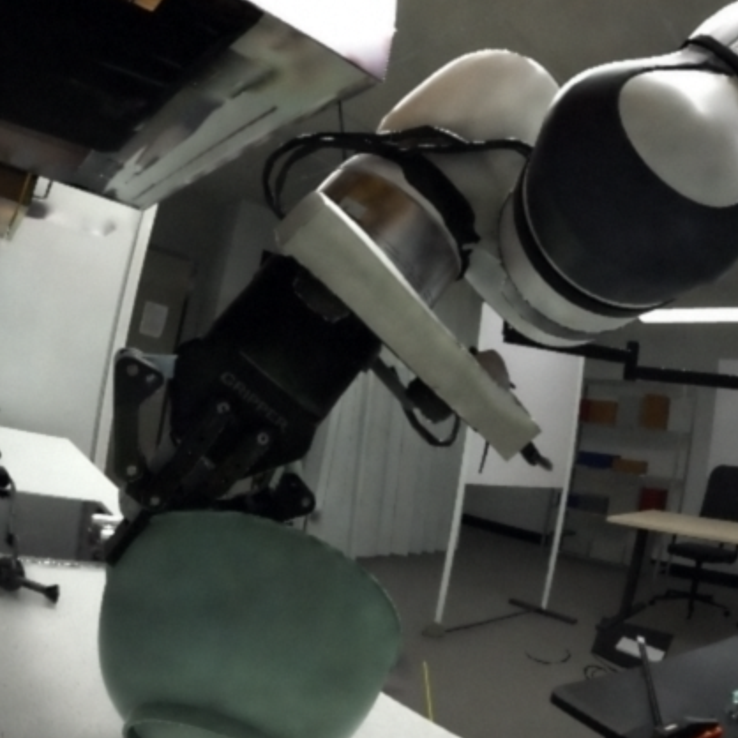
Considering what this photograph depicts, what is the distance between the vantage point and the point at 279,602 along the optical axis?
214mm

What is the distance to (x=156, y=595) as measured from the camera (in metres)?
0.211

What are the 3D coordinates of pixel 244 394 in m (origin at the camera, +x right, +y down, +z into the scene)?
(-0.059, 0.012, 0.257)

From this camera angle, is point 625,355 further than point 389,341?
Yes

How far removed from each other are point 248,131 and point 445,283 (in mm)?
522

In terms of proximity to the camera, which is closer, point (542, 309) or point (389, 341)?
point (389, 341)

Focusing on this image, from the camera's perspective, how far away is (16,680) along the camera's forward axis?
288 mm

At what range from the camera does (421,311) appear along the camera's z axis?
186 mm

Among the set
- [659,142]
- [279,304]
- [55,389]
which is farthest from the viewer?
[55,389]

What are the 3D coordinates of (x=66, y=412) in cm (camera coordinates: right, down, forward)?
(-90.5, 14.2, 148.0)

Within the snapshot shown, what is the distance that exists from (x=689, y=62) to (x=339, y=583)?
0.911ft

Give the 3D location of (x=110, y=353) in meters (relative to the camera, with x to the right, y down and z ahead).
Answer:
(-0.795, -0.037, 1.569)

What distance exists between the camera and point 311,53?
1.576 ft

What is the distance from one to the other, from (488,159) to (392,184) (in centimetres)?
5.2

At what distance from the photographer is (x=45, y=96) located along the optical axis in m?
0.552

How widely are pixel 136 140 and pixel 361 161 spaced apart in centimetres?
63.8

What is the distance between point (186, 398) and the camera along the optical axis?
24.5cm

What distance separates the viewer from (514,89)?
0.856 feet

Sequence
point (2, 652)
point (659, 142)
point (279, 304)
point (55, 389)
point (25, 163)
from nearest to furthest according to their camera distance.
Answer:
point (659, 142) → point (279, 304) → point (2, 652) → point (25, 163) → point (55, 389)

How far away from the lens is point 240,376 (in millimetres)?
255

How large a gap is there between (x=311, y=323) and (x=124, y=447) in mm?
103

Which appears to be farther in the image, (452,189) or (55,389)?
(55,389)

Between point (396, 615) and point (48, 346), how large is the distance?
1.524 meters
